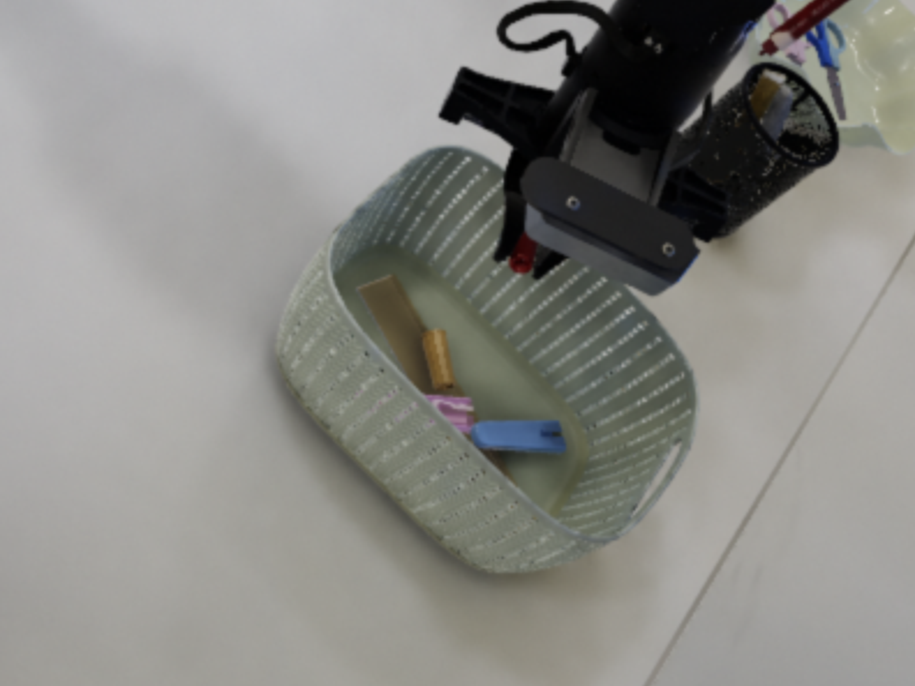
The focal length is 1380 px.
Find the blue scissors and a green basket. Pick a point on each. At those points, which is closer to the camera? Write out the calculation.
Blue scissors: at (832, 61), depth ~ 116.3 cm
Green basket: at (326, 363), depth ~ 67.2 cm
Comparison: 67.2 < 116.3
Closer: green basket
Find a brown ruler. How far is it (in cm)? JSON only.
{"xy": [400, 338], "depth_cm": 77.2}
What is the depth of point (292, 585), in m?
0.665
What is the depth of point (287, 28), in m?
0.856
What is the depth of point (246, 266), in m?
0.746
